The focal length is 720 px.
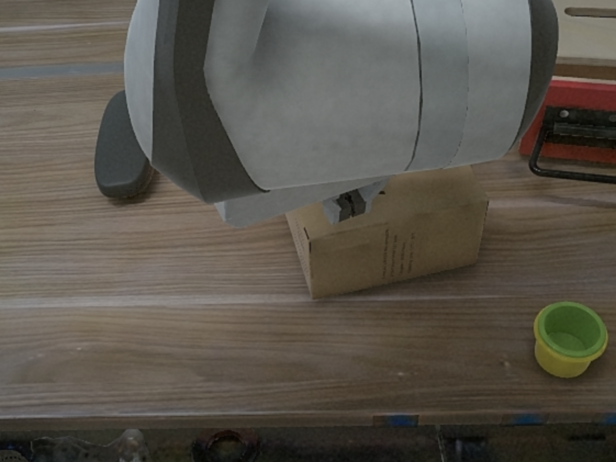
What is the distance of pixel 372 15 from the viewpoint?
0.271 metres

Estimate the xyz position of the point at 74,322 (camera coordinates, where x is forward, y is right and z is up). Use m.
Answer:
(0.640, -0.208, -0.081)

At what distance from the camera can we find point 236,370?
59.7 cm

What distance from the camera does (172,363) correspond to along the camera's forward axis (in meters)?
0.605

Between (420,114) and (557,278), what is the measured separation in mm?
404

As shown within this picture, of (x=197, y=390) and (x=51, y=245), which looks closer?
(x=197, y=390)

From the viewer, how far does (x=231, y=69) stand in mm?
245

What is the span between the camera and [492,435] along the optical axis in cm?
145.0

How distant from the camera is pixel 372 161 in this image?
0.297 meters

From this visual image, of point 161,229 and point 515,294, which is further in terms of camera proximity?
point 161,229

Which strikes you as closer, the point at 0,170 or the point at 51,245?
the point at 51,245

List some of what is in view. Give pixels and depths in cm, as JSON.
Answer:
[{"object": "dark ring", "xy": [250, 448], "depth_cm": 143.1}, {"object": "small cup", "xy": [564, 329], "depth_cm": 59.1}]

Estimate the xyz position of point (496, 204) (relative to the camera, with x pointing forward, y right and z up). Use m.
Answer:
(0.698, 0.183, 0.025)

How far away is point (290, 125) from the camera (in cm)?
27.4

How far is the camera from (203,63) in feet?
0.782

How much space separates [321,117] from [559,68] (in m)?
0.582

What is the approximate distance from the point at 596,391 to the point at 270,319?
10.66 inches

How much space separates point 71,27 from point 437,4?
788 mm
